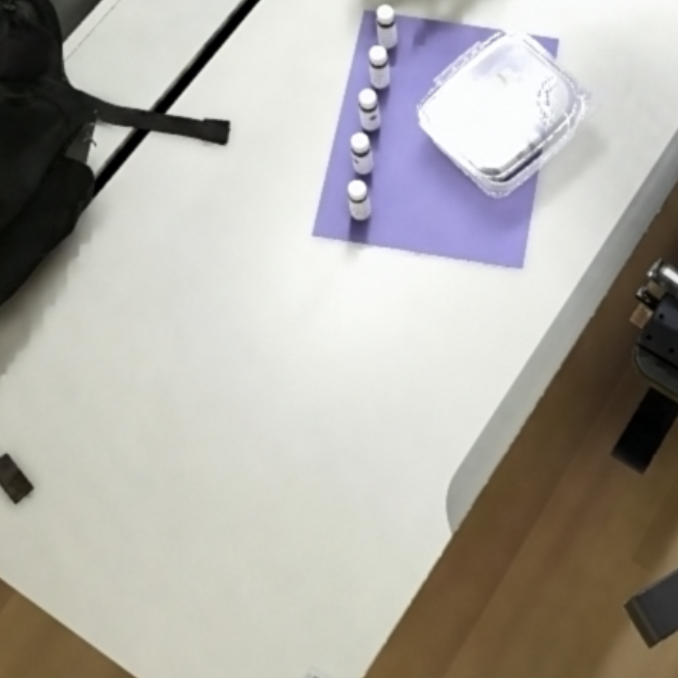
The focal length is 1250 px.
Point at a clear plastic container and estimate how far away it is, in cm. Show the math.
Position in the image: (504, 87)
Edges: (452, 160), (554, 58)
Size in the image = √((554 - 452)² + (160 - 58)²) = 144 px
Actual size ≈ 18.6 cm
Distance = focal length · actual size / size in the image = 1250 · 18.6 / 144 = 161.5 cm
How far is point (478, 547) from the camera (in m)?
2.102
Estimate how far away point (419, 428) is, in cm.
145.4
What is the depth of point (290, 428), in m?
1.448
